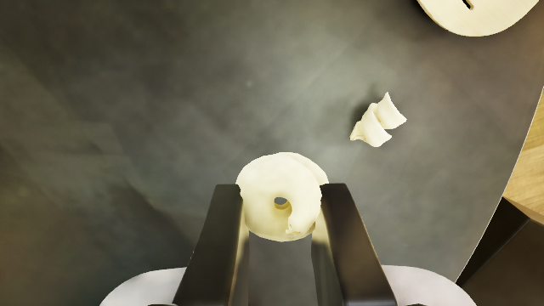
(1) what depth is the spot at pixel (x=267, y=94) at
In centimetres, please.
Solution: 16.9 cm.
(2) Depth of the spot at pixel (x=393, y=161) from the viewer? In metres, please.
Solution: 0.197 m.
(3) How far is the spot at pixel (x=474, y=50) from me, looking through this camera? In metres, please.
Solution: 0.170 m.
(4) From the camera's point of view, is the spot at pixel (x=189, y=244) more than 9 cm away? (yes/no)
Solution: Yes.
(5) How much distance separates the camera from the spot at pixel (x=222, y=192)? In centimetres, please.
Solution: 7.0 cm.
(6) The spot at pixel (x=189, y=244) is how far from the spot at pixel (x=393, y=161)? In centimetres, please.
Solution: 13.7 cm.
